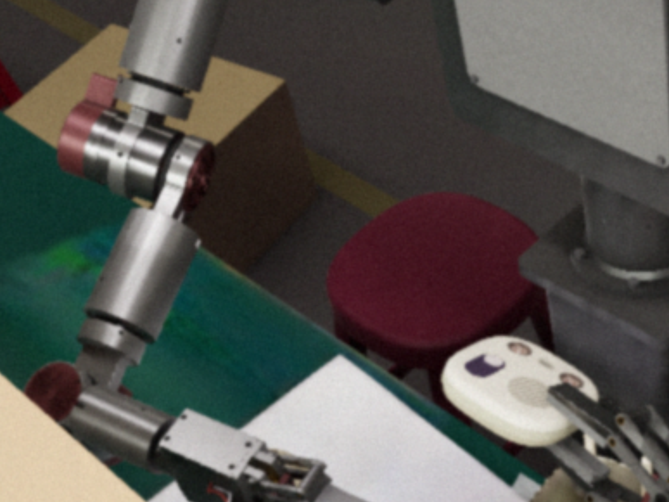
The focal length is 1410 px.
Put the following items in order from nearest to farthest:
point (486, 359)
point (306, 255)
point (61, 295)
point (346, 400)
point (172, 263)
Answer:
point (486, 359) → point (172, 263) → point (346, 400) → point (61, 295) → point (306, 255)

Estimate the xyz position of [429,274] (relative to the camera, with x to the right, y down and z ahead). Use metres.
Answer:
(0.134, 0.033, 1.988)

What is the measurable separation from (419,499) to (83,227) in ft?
2.04

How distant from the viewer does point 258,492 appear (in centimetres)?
109.6

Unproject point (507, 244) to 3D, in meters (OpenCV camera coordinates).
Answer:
(0.246, -0.009, 1.998)

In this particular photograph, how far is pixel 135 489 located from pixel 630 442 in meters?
0.61

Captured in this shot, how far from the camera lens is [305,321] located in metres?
1.55

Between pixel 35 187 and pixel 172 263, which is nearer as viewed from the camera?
pixel 172 263

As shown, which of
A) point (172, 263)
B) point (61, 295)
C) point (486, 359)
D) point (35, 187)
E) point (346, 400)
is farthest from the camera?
point (35, 187)

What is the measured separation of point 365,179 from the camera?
2.87 meters

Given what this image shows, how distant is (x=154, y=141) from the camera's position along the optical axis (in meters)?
1.32

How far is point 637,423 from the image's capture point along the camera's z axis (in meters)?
0.98

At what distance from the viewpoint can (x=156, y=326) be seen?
4.213ft

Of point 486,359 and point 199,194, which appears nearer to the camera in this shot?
point 486,359

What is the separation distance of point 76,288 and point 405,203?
0.61 m

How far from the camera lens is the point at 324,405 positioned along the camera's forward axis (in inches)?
57.11

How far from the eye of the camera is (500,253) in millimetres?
1989

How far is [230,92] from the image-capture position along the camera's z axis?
2.66 meters

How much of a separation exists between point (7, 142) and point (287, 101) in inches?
34.02

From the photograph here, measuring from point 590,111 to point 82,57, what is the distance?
1944 millimetres

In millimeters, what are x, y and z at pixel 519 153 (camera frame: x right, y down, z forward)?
(372, -196, 2830)

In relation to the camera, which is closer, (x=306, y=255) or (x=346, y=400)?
(x=346, y=400)

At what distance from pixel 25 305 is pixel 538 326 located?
782 millimetres
